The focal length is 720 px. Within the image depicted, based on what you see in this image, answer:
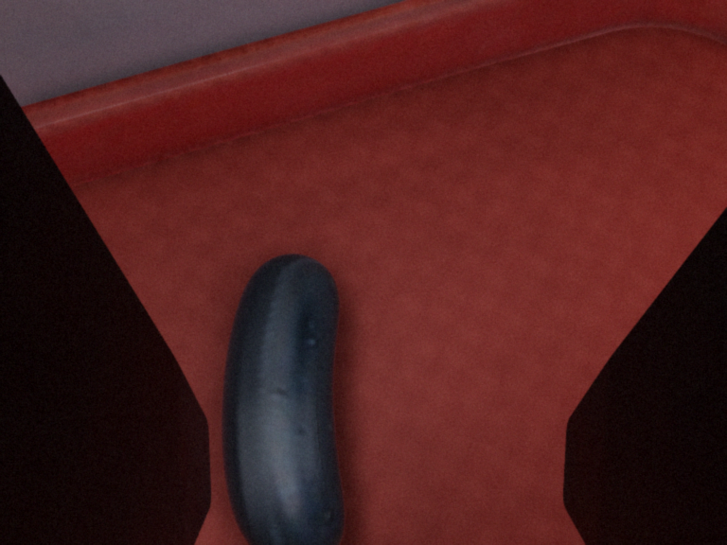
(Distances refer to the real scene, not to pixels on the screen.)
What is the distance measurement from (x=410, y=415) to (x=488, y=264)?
1.73 inches

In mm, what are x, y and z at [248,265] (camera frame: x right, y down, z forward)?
(-29, -2, 184)

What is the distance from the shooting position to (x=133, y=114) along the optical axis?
187 mm

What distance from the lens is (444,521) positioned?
6.31 inches

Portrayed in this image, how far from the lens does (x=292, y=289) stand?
0.156 m

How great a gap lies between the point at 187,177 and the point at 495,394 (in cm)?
9.9

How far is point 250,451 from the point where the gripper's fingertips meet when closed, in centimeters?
5.8

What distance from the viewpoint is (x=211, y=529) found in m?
0.160

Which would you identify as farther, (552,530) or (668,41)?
(668,41)

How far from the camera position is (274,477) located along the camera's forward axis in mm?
141

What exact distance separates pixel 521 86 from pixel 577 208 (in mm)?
40

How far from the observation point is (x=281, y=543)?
139 mm

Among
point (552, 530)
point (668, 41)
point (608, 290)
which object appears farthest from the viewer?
point (668, 41)

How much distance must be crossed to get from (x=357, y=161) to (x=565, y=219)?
2.26 inches

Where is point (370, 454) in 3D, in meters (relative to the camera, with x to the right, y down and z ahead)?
(0.002, 0.042, 0.166)

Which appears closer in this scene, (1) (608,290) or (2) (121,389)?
(2) (121,389)

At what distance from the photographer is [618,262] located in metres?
0.183

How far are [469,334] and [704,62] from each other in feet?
0.355

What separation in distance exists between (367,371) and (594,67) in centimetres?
11.0

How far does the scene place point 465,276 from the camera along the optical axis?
18.2 centimetres

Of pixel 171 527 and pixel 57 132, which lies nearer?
pixel 171 527

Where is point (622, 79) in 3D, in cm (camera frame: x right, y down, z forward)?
(7.4, -5.5, 20.4)

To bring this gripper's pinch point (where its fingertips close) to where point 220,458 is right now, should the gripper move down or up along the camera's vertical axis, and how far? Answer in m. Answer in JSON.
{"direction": "down", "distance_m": 0.019}

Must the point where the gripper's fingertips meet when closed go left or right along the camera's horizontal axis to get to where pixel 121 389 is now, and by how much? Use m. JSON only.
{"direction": "left", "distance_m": 0.024}

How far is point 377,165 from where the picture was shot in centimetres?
19.4

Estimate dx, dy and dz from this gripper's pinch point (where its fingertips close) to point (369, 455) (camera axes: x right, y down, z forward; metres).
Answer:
(-0.002, 0.018, 0.073)

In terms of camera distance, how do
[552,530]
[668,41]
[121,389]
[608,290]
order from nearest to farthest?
1. [121,389]
2. [552,530]
3. [608,290]
4. [668,41]
